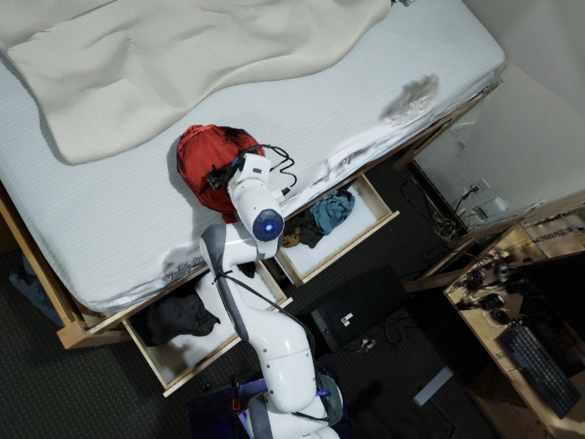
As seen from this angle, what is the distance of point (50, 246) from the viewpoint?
103.3 cm

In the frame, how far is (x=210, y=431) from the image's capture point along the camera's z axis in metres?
1.358

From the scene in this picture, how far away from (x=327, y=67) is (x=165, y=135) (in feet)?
2.085

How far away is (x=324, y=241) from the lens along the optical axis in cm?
187.1

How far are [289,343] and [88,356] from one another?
5.678 feet

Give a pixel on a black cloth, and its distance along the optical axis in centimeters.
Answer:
(175, 308), 153.3 centimeters

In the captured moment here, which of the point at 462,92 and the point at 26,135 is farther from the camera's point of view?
the point at 462,92

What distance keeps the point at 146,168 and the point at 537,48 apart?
1768mm

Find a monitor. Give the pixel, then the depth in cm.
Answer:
[565,275], 150.3 cm

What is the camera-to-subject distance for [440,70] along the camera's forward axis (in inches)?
59.33

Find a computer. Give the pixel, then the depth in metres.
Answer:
(332, 322), 1.857 metres

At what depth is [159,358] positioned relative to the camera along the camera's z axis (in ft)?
5.102

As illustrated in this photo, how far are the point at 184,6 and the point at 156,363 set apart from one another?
4.463ft

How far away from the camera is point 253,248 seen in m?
0.802

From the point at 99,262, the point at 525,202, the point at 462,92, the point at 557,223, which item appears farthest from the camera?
the point at 525,202

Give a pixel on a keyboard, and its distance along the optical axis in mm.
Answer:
[519,349], 1677 mm

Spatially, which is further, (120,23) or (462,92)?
(462,92)

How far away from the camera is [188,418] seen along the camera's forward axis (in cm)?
135.5

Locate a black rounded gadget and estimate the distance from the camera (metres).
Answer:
(493,315), 1.641 metres

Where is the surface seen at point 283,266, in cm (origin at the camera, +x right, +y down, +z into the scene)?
(-4.6, 22.9, 176.9)

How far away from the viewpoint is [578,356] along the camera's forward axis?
1761mm

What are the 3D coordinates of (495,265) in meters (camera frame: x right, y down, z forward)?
(1.003, 0.228, 1.804)
